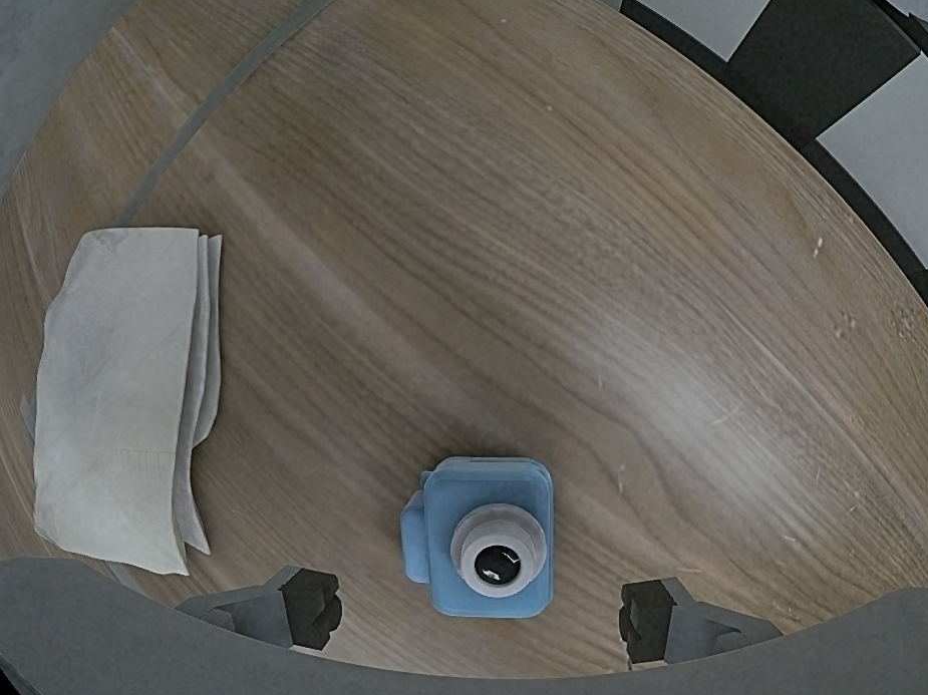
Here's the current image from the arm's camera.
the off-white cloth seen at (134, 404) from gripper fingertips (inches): 7.5
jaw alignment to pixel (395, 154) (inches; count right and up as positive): [-1.8, +6.4]
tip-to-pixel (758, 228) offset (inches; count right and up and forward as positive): [+5.2, +5.1, +3.0]
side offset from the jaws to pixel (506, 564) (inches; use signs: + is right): +0.3
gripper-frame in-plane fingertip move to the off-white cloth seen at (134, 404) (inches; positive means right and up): [-7.0, +1.5]
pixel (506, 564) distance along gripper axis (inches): 0.9
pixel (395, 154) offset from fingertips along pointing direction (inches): 3.0
